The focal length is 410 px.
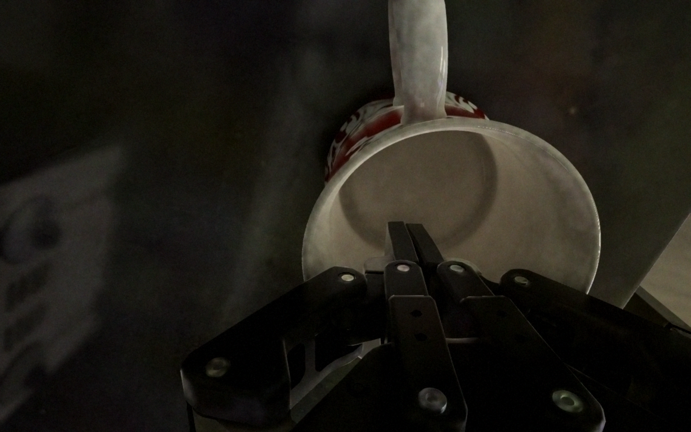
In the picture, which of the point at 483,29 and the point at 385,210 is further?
the point at 385,210

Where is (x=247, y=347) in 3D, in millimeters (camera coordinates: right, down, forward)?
(-22, 30, 91)

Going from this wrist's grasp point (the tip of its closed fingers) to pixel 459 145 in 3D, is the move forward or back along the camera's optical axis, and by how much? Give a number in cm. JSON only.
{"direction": "forward", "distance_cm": 2.3}

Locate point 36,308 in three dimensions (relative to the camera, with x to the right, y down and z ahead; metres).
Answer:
(-0.193, 0.058, 0.254)

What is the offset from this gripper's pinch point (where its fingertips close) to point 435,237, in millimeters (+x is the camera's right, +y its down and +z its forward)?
(24, 0, 42)

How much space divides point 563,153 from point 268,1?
0.160m

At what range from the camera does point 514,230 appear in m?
0.175

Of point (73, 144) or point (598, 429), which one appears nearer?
point (598, 429)

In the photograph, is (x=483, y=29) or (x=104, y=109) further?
(x=104, y=109)

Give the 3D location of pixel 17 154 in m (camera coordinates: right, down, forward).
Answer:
(-0.175, -0.033, 0.216)

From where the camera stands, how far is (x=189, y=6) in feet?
0.609

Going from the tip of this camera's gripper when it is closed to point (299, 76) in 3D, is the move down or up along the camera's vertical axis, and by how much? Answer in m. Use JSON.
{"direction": "up", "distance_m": 0.079}

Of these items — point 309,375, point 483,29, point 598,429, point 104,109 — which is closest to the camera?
point 598,429

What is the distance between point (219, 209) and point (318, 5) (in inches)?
4.52

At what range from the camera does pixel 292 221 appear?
0.737ft

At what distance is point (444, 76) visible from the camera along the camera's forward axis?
4.49 inches

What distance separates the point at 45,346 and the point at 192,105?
19.6 centimetres

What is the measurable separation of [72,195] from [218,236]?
0.083m

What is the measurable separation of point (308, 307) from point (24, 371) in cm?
28.0

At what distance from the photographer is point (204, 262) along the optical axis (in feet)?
0.776

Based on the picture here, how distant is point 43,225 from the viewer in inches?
9.12

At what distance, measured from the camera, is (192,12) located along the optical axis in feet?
0.612

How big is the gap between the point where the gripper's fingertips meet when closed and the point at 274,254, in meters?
0.088

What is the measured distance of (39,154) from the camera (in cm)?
21.5

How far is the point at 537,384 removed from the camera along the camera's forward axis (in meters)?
0.078

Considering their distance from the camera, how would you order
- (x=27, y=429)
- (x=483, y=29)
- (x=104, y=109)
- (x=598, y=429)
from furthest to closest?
(x=27, y=429), (x=104, y=109), (x=483, y=29), (x=598, y=429)

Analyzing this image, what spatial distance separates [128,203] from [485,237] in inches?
7.49
